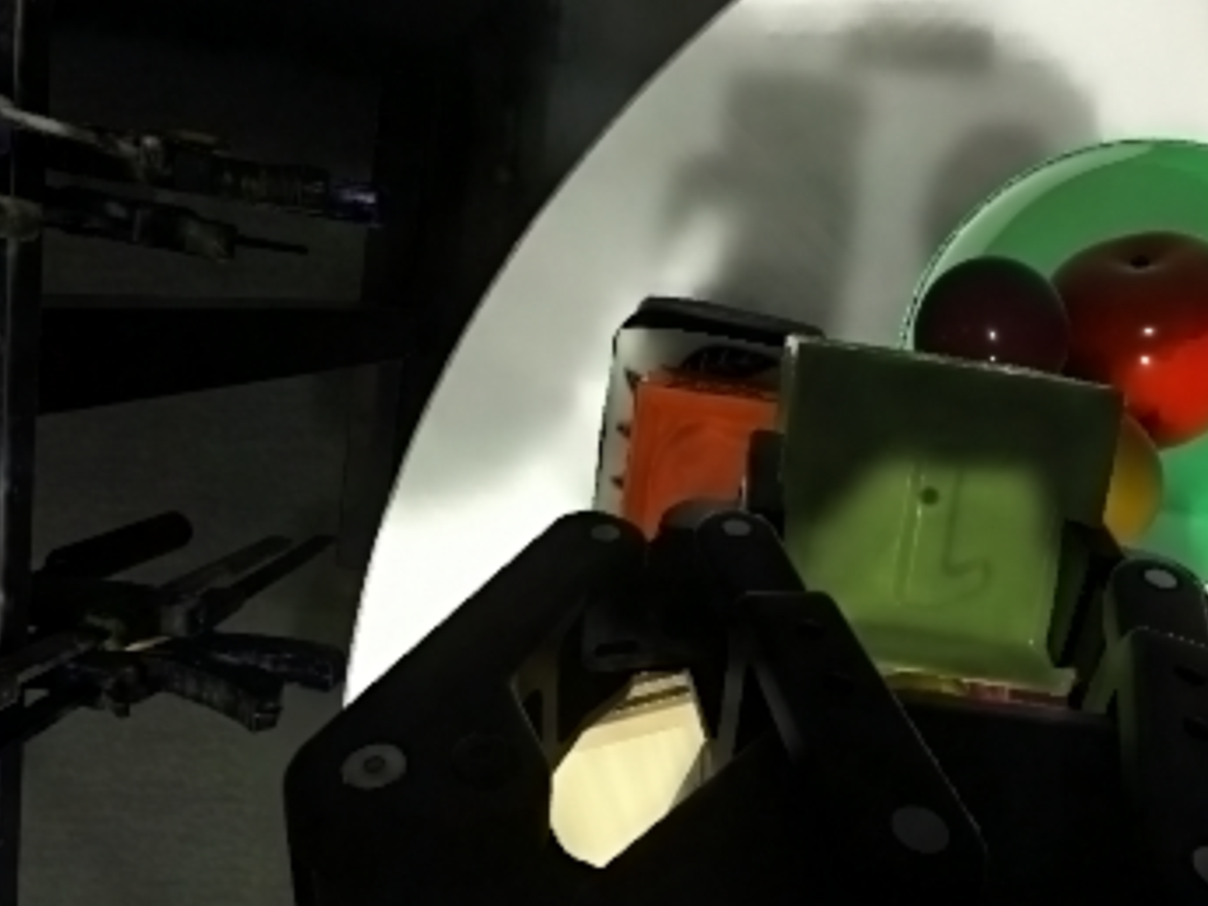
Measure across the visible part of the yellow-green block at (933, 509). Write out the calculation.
Physical span ≈ 5.4 cm
Edge pixels: (908, 671), (958, 357)
Span in pixels = √((958 - 908)² + (671 - 357)²) = 318 px
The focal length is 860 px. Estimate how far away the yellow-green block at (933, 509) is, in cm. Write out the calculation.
Distance = focal length × physical span / span in pixels = 860 × 5.4 / 318 = 14.6 cm
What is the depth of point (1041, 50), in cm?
34.4
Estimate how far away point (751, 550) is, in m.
0.118
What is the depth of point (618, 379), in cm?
29.6
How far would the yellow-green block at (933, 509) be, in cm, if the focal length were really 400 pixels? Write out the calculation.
Distance = focal length × physical span / span in pixels = 400 × 5.4 / 318 = 6.8 cm
